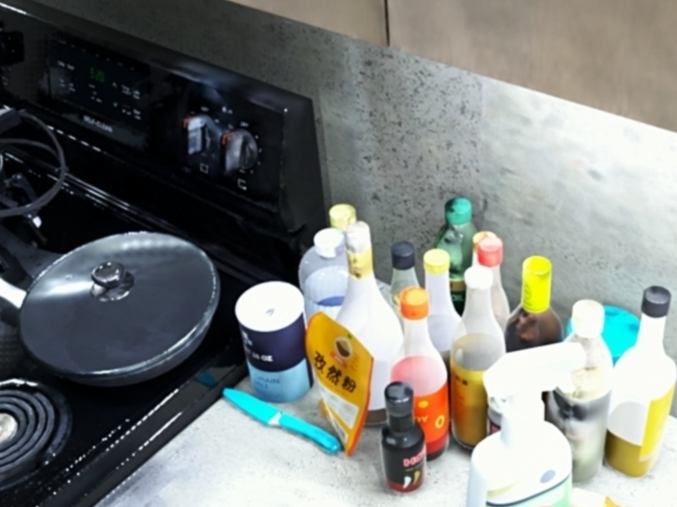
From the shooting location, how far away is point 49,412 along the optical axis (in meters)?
1.214

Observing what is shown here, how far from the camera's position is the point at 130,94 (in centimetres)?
138.8

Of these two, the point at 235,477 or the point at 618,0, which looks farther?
the point at 235,477

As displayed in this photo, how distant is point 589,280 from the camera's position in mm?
1163

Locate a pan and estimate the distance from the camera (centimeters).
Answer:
(102, 381), 119.2 centimeters

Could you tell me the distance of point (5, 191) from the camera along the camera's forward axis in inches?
53.74

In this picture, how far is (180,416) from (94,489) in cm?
14.3

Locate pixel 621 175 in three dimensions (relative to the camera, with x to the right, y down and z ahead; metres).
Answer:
(0.305, -0.084, 1.050)

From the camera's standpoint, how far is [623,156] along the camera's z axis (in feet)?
3.400

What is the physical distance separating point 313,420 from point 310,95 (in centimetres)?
43.8

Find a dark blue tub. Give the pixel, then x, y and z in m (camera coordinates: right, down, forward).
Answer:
[283, 335], at (-0.069, 0.102, 1.196)

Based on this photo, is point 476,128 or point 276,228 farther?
point 276,228

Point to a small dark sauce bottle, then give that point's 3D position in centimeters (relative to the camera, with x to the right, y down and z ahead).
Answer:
(400, 472), at (7.2, 25.3, 110.7)

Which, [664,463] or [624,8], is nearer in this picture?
[624,8]

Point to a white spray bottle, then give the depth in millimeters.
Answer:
[540, 467], 980 millimeters

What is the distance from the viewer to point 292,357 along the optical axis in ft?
4.019

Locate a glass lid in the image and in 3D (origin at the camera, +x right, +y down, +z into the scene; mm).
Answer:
[61,326], at (-354, 94, 1226)

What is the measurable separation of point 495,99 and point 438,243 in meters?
0.203

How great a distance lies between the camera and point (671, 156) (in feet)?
3.269

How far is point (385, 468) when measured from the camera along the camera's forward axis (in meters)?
1.121

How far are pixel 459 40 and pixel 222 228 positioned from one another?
0.748 meters

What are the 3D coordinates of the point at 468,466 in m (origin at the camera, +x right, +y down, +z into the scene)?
(0.157, 0.258, 1.161)
